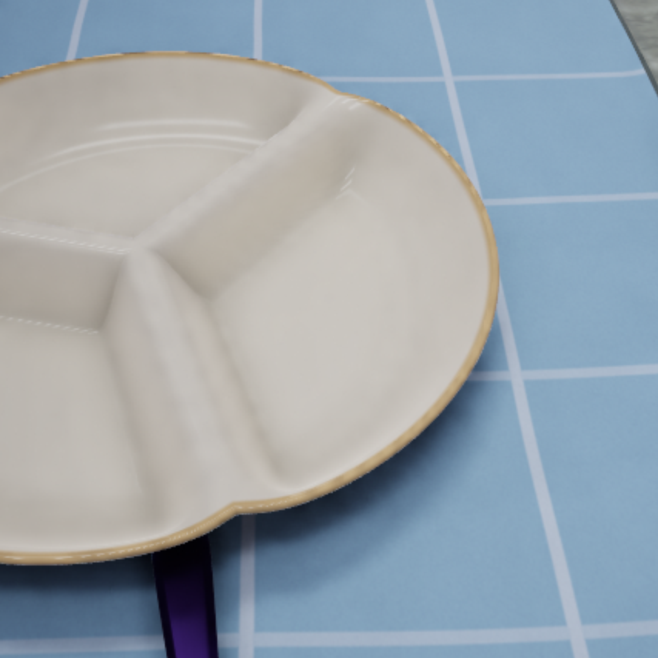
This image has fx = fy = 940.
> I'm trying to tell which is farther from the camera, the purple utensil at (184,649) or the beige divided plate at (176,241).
the beige divided plate
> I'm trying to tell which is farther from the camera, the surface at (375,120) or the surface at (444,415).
the surface at (375,120)
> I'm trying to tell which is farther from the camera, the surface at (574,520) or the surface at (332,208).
the surface at (332,208)
